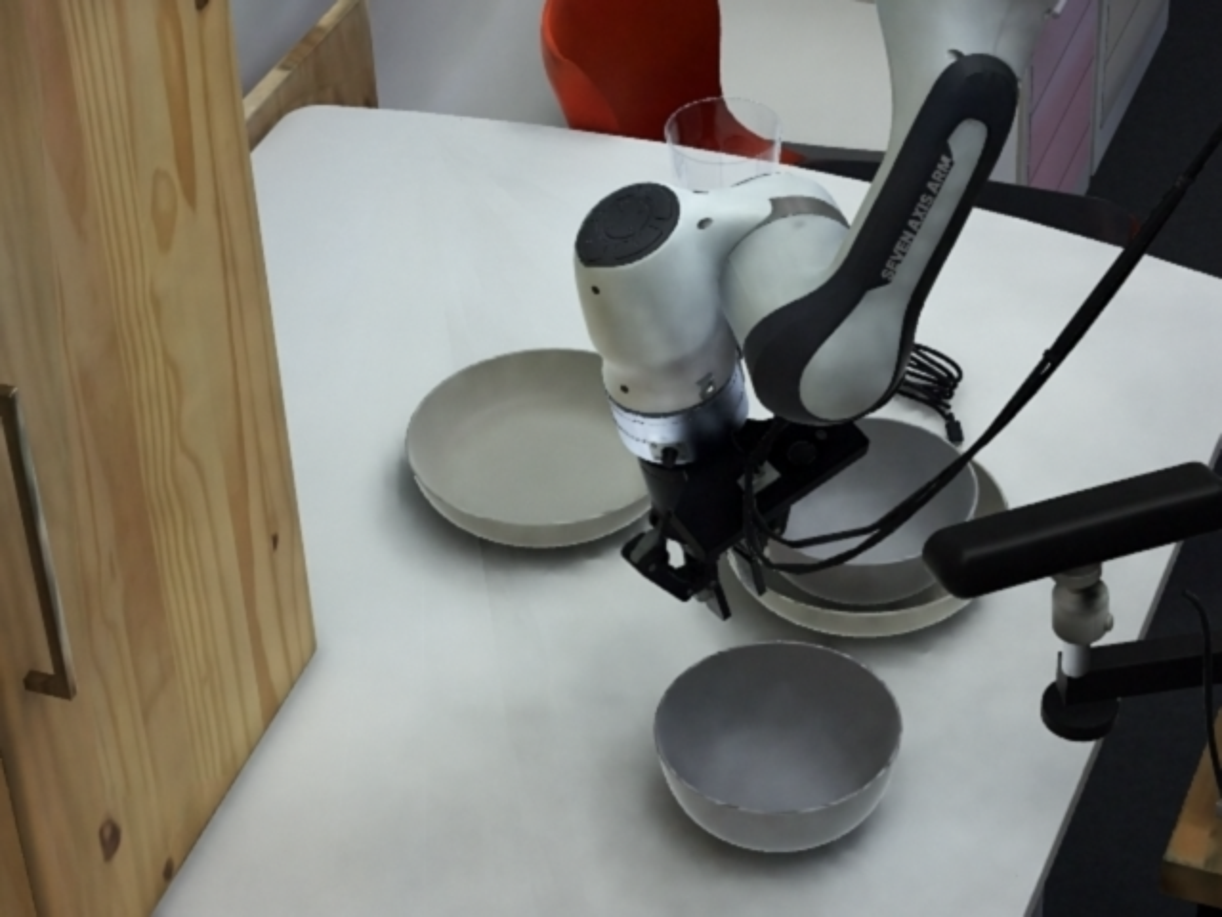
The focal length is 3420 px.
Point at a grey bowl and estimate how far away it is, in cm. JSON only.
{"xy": [778, 770], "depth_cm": 238.4}
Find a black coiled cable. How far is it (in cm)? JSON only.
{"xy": [953, 432], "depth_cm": 265.8}
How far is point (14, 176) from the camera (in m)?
1.923
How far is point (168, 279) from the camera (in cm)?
214.2
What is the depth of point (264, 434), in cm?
233.3
